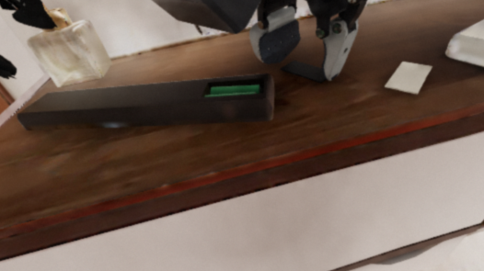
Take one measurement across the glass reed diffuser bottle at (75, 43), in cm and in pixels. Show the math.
Actual size ≈ 7.3 cm
Endpoints: (43, 66), (95, 30)
Apparent size = √((95 - 43)² + (66 - 30)²) = 63 px
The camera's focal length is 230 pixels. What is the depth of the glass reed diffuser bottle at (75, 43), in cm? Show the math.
Depth = focal length · actual size / apparent size = 230 · 7.3 / 63 = 26.7 cm
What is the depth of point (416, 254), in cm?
27.6
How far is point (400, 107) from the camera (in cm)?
17.6
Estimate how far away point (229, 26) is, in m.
0.105
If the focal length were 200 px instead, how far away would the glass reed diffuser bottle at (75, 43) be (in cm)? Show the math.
Depth = focal length · actual size / apparent size = 200 · 7.3 / 63 = 23.2 cm
